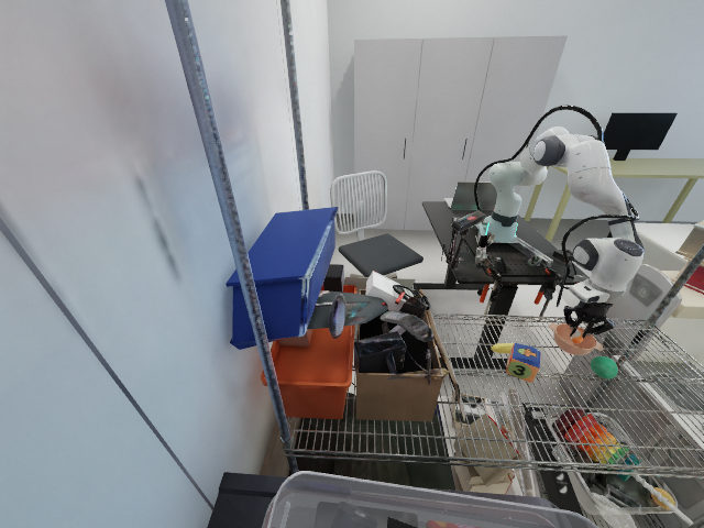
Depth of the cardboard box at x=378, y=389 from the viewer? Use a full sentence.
The photo places the cardboard box at x=378, y=389 at a depth of 739 millimeters.
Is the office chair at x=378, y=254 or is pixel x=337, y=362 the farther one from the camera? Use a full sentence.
For the office chair at x=378, y=254 versus pixel x=337, y=362, the deeper object is the office chair at x=378, y=254.
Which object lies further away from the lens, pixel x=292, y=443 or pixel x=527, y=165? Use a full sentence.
Given pixel x=292, y=443 and pixel x=527, y=165, the farther one from the lens is pixel x=527, y=165.
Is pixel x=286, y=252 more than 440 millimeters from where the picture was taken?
yes
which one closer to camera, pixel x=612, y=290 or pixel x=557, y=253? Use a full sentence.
Of pixel x=612, y=290 and pixel x=557, y=253, the lower depth value goes to pixel x=612, y=290.
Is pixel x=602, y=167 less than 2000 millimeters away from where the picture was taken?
yes
